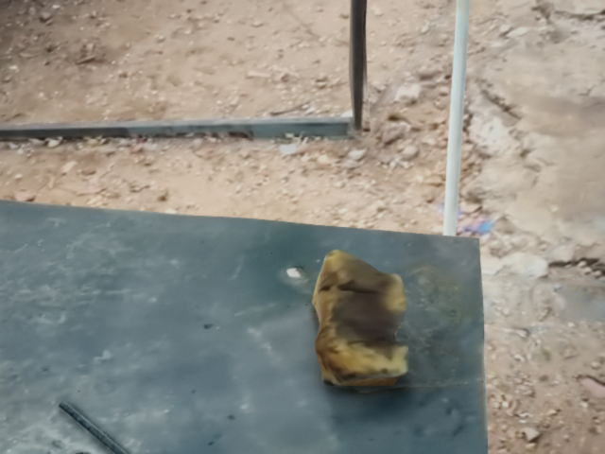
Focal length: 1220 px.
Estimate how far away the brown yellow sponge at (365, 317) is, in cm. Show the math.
True size ≈ 8.9 cm
Endpoints: (318, 320), (404, 315)
Size in the image = sqrt((404 - 318)^2 + (320 - 315)^2) = 86 px
Depth = focal length * true size / size in the image = 1220 * 8.9 / 86 = 126.3 cm
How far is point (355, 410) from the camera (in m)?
1.18
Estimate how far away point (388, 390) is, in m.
1.20
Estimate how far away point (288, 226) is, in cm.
139.6
